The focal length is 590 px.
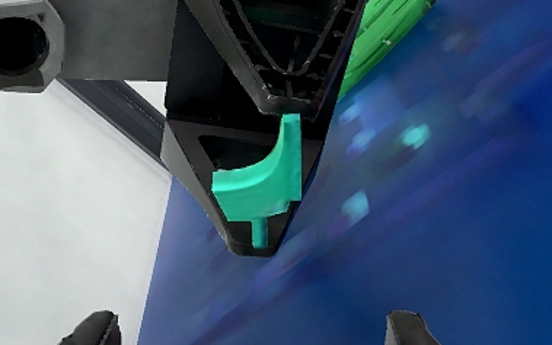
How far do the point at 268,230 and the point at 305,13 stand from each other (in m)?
0.074

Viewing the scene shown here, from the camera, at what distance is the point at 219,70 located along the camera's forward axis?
0.219 m

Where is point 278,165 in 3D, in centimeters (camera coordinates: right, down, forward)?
(0.1, -0.2, 15.3)

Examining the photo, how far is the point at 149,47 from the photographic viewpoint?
0.234m

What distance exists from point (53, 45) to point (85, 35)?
0.019 m

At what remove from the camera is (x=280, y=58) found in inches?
8.94

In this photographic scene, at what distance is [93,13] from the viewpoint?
21.3cm

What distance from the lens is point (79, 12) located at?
209 millimetres

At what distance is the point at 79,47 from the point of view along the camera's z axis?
217mm

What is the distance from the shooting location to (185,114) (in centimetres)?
22.9

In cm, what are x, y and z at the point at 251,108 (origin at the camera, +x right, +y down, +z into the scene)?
(-1.0, -2.6, 23.9)

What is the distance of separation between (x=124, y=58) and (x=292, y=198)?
10.9 centimetres

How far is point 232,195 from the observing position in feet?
0.519

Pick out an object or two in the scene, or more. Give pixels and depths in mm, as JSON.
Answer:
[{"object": "green lighter", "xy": [376, 47], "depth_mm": 482}, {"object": "teal trigger", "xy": [274, 175], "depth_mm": 155}]

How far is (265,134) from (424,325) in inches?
5.66
